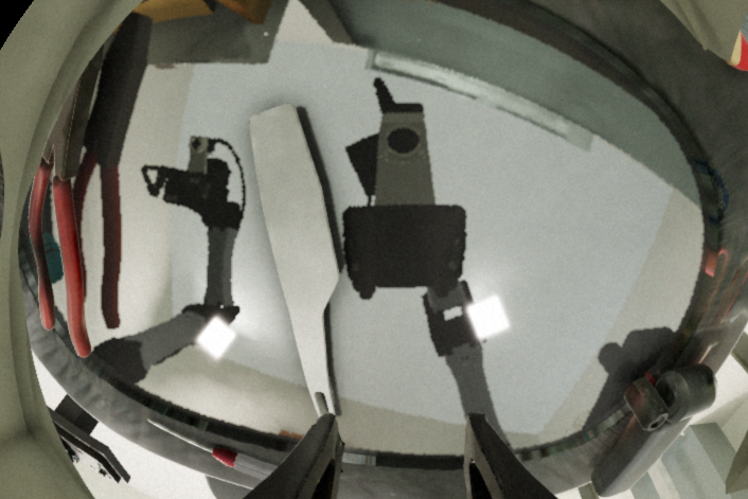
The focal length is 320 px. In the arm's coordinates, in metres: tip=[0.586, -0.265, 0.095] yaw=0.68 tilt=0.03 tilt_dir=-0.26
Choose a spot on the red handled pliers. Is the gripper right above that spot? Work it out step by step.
Red handled pliers: pixel (71, 140)
Where the gripper would land: (400, 333)
Error right in the image ≈ -0.138 m
Error up in the image ≈ 0.106 m
Image right, in the arm's axes = (cos(yaw), sin(yaw)) = (cos(0.68), sin(0.68)) = (0.778, 0.629)
Image up, in the arm's axes = (-sin(yaw), cos(yaw)) = (-0.629, 0.778)
Move = error right × image right + error up × image up = -0.138 × (0.778, 0.629) + 0.106 × (-0.629, 0.778) = (-0.174, -0.004) m
Goal = tip + move = (0.586, -0.265) + (-0.174, -0.004) = (0.412, -0.269) m
Length of the move = √((-0.174)² + (-0.004)²) = 0.174 m
Lined up (within 0.02 m)? 0.174 ≥ 0.02, so no
